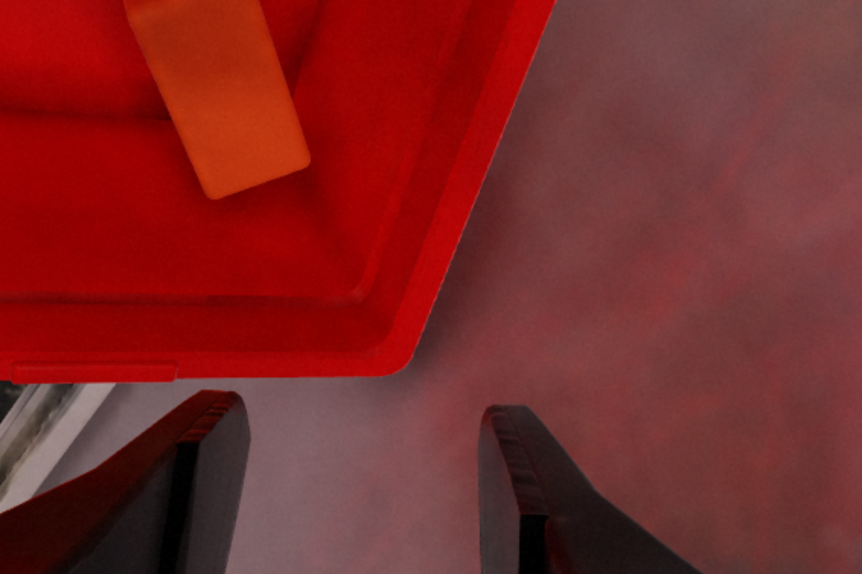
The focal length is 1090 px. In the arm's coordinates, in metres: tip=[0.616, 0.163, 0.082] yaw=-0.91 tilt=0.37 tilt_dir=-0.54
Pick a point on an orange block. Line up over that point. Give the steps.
Orange block: pixel (233, 92)
Where the gripper would land: (251, 80)
Error right in the picture ≈ -0.004 m
Error up in the picture ≈ -0.002 m
Picture right, in the arm's axes = (cos(yaw), sin(yaw)) = (cos(-0.91), sin(-0.91)) = (0.614, -0.790)
Picture up, in the arm's axes = (-sin(yaw), cos(yaw)) = (0.790, 0.614)
Move = error right * picture right + error up * picture up = -0.004 * (0.614, -0.790) + (-0.002) * (0.790, 0.614) = (-0.004, 0.002) m
Target = tip + move = (0.616, 0.163) + (-0.004, 0.002) = (0.612, 0.165) m
Length of the move = sqrt((-0.004)^2 + 0.002^2) = 0.004 m
Already lined up (within 0.02 m)? 0.004 < 0.02, so yes
